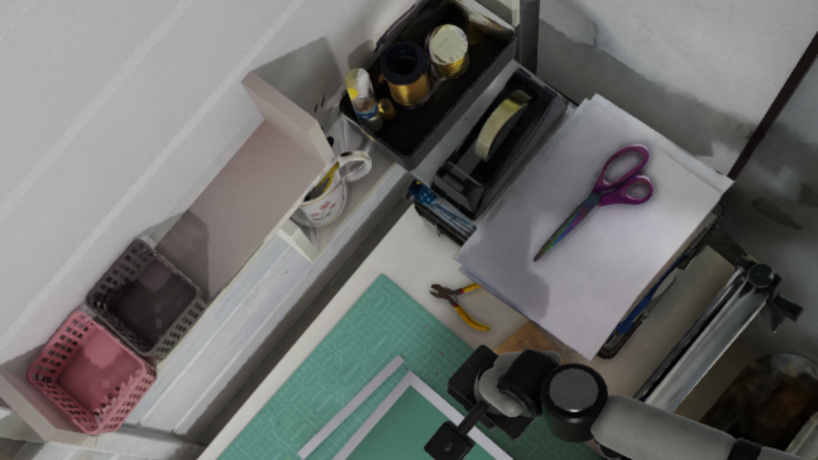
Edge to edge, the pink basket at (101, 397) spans 11 centimetres.
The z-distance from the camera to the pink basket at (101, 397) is 103 centimetres.
